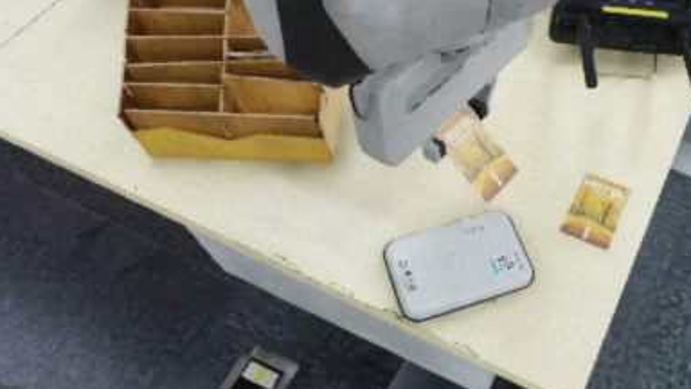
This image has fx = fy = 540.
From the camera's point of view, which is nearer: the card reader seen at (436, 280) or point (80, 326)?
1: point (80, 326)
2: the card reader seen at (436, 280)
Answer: 2: the card reader seen at (436, 280)
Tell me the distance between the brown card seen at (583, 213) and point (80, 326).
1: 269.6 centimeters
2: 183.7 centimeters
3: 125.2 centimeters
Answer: 3: 125.2 centimeters
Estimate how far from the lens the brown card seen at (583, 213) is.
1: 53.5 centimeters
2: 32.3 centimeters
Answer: 1: 53.5 centimeters
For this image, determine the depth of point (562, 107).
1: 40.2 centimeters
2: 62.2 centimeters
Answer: 2: 62.2 centimeters
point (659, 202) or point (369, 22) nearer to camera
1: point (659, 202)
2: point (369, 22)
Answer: 2: point (369, 22)
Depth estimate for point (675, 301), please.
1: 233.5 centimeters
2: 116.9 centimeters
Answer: 2: 116.9 centimeters
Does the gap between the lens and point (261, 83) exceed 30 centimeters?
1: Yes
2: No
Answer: 1: Yes
